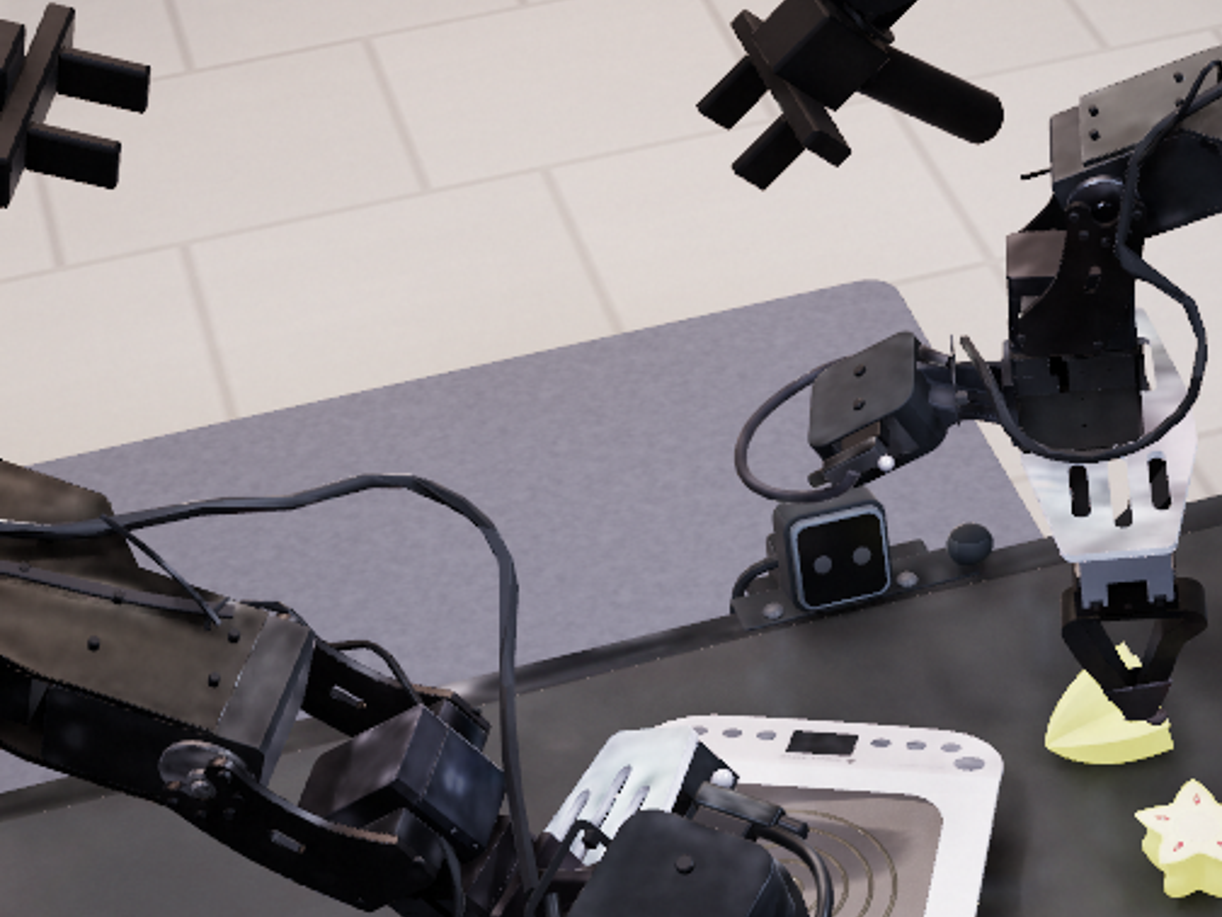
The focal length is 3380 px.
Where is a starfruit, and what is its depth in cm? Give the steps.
Pixel: (1203, 847)
Edges: (1168, 895), (1207, 790)
Span in the image = √((1207 - 1168)² + (895 - 790)²) = 112 px
True span ≈ 4.6 cm
Distance from the camera = focal length · true span / span in the image = 3380 · 4.6 / 112 = 138.8 cm
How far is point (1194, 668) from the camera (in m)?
1.46
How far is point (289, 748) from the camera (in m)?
1.45
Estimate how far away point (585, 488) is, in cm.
282.1
